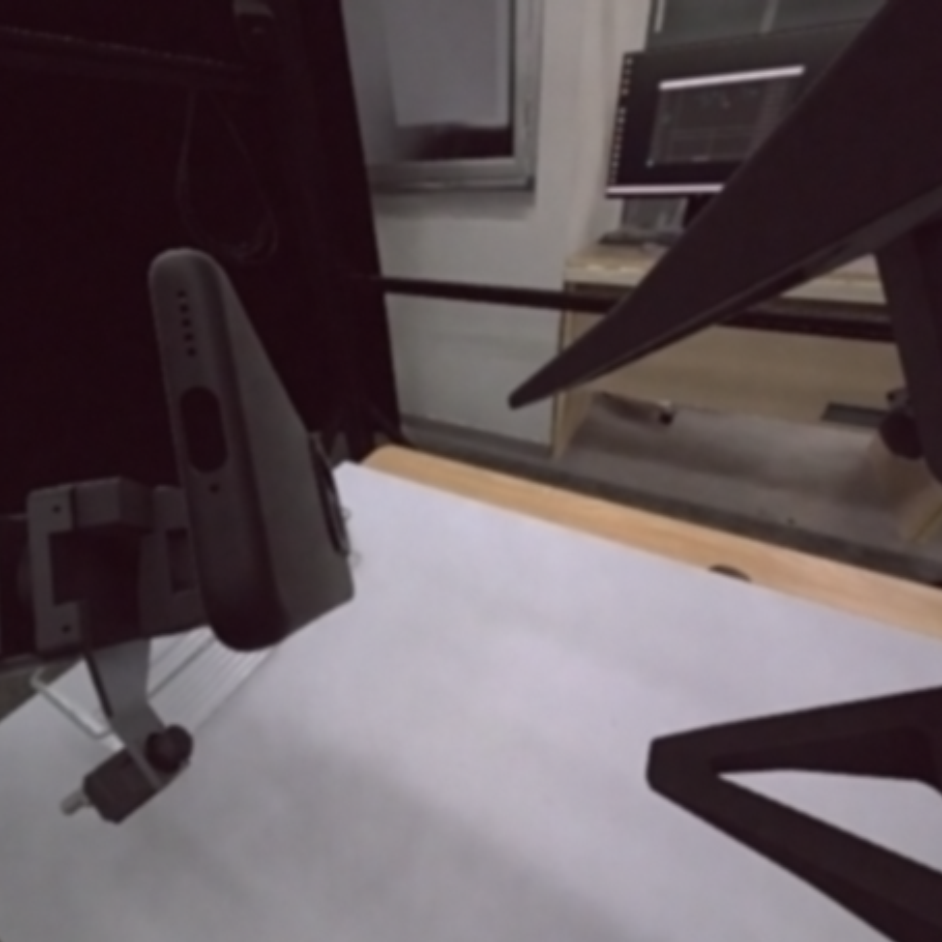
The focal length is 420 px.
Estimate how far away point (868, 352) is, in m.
1.112
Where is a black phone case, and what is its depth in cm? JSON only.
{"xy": [272, 531], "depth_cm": 7.6}
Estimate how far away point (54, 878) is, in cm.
27.6
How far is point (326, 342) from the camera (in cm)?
139.5
